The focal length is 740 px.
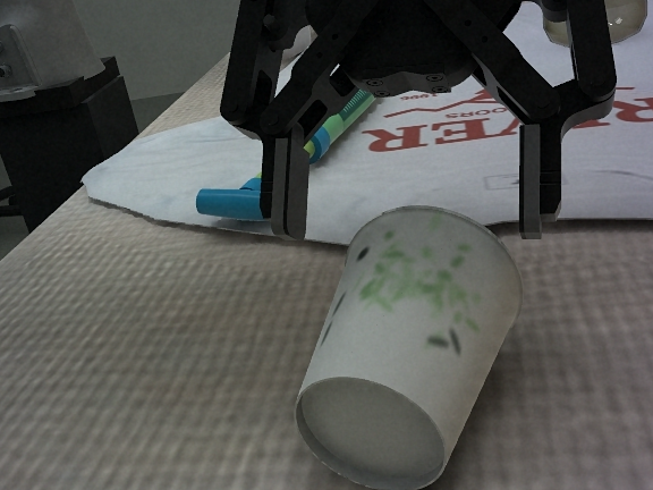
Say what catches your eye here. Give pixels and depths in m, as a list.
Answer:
- white cup (401, 329): 0.235 m

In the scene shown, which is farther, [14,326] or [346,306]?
[14,326]

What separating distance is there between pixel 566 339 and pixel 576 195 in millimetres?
127

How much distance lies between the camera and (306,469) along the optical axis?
0.866 ft

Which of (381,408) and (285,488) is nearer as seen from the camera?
(381,408)

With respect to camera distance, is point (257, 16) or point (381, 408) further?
point (257, 16)

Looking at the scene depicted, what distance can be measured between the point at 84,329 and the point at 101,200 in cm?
19.6

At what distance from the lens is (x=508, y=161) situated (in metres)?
0.477

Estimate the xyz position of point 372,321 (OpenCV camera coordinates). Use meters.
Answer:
(0.015, 0.025, 0.239)

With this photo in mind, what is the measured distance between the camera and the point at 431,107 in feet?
2.046

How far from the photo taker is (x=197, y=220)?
0.480 meters

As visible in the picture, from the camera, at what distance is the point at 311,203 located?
471 mm

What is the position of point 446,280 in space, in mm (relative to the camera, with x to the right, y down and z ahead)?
(41, 12, 253)

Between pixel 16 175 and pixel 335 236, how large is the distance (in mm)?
705

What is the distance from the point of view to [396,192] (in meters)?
0.463

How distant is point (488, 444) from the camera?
0.262 metres

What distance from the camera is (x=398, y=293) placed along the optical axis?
247 millimetres
